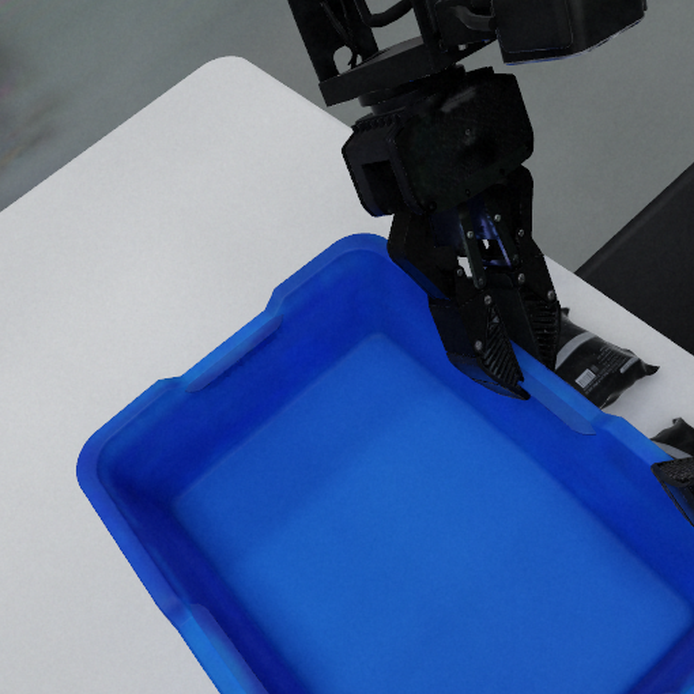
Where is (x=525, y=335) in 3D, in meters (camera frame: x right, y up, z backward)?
(0.100, 0.006, -0.449)

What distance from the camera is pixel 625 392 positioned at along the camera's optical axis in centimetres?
61.1

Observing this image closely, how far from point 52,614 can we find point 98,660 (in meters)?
0.057

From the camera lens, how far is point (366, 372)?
0.542 metres

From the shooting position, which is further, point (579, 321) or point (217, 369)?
point (579, 321)

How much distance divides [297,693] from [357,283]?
0.819 ft

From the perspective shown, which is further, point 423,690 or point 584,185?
point 584,185

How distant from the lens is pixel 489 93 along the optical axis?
0.393 metres

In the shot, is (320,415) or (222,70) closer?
(320,415)

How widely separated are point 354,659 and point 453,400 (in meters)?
0.172

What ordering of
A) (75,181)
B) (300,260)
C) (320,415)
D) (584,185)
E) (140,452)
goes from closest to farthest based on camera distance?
(140,452) → (320,415) → (300,260) → (75,181) → (584,185)

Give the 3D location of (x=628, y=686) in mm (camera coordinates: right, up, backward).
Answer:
(146, -177, -414)

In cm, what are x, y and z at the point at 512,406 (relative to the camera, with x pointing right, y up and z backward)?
(9.7, -3.5, -47.2)

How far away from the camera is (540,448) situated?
47.3 cm

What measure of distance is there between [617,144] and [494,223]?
4.746 feet

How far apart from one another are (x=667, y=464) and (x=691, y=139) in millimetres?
1546

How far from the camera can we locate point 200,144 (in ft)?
2.771

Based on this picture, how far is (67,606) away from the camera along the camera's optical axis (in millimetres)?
606

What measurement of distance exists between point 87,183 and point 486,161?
1.880 feet

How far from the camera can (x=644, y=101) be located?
69.97 inches

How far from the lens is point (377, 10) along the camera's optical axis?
6.926ft

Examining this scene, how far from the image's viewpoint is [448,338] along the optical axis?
1.431 feet

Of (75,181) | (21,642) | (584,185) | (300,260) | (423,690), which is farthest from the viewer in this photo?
(584,185)
